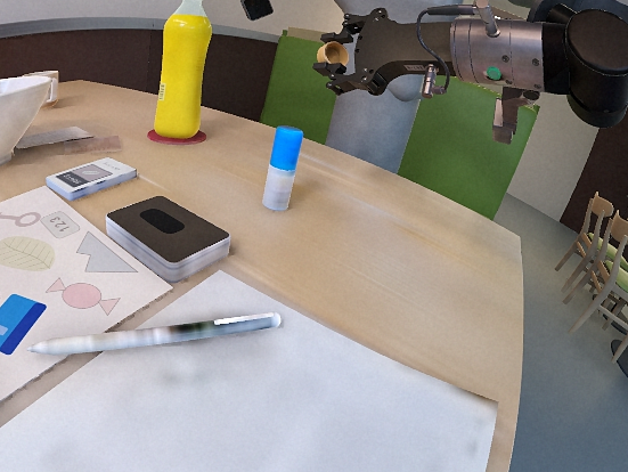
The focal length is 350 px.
Operator: I'd like the distance from the camera to the small dark box at (x=164, y=232).
(a) 50.5 cm (b) 23.4 cm (c) 10.8 cm
Robot: (b)
Operator: From this vantage point, how far off is the pen at (x=132, y=341)?
(a) 24.2 cm (b) 15.6 cm
Robot: (b)
Operator: I'd like to know which is nearer the camera: the flat illustrated page at (x=33, y=287) or the surface at (x=0, y=401).
(a) the flat illustrated page at (x=33, y=287) (b) the surface at (x=0, y=401)
Robot: (b)
Operator: Depth to the surface at (x=331, y=385), please.
(a) 17.5 cm (b) 8.2 cm (c) 1.8 cm (d) 3.8 cm
Robot: (a)
Operator: What is the depth value of the surface at (x=171, y=382)?
(a) 7.3 cm (b) 15.0 cm
Robot: (b)
Operator: Next, the distance between the small dark box at (x=164, y=232) and the pen at (x=132, y=341).
(a) 4.9 cm (b) 7.0 cm (c) 9.8 cm
Robot: (c)
Operator: Which of the surface at (x=107, y=170) or the surface at (x=381, y=456) is the shorter distance from the camera?
(a) the surface at (x=381, y=456) (b) the surface at (x=107, y=170)
Robot: (a)
Operator: Distance between the flat illustrated page at (x=33, y=287) and the surface at (x=0, y=401) please
(a) 8.7 cm (b) 4.9 cm
Robot: (a)
